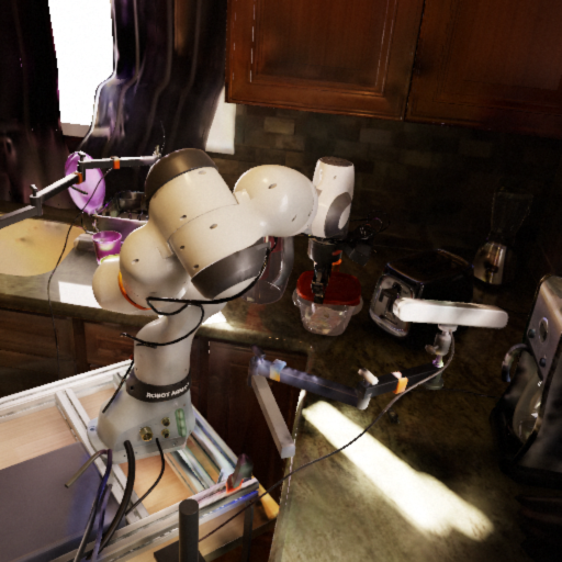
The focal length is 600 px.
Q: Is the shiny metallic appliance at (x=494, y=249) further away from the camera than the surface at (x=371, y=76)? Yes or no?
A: Yes
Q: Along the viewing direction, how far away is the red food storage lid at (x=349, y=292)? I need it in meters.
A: 1.47
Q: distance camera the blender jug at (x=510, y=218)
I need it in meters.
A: 1.72
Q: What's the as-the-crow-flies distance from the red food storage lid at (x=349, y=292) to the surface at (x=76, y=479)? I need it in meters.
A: 0.73
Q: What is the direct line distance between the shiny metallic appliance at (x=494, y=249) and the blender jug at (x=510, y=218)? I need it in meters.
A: 0.10
